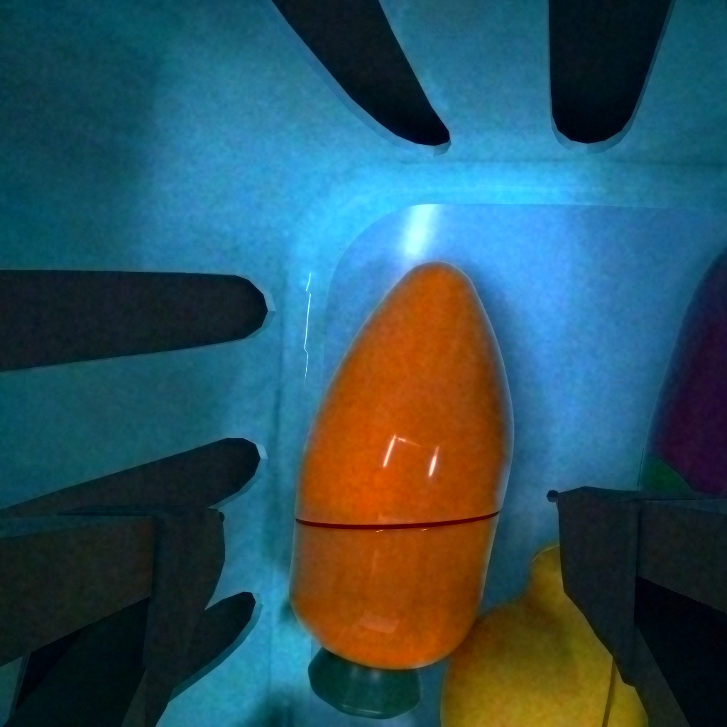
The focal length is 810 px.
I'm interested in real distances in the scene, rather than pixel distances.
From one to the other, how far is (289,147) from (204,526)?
64 millimetres

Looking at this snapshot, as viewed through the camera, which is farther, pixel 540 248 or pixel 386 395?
pixel 540 248

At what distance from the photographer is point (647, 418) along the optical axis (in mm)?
152

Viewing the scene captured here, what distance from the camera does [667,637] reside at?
0.098 metres

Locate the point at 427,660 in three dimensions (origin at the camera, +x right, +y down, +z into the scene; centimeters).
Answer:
(1.1, 5.0, 13.7)

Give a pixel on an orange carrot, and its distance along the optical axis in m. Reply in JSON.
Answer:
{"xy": [432, 351], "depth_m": 0.130}

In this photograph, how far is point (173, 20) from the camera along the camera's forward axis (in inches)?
3.67

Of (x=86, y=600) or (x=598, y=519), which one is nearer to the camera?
(x=86, y=600)

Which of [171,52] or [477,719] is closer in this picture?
[171,52]

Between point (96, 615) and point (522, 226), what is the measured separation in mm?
106

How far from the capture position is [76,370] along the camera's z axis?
11.4 cm

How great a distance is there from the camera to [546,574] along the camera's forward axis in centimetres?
14.3

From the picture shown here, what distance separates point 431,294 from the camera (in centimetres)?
13.5

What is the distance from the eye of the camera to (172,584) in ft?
0.332

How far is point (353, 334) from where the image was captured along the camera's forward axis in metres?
0.164

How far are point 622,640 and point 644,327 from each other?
0.219 ft

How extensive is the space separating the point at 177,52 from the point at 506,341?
0.084 metres

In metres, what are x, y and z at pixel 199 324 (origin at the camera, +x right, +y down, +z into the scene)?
(-0.036, -0.009, 0.175)
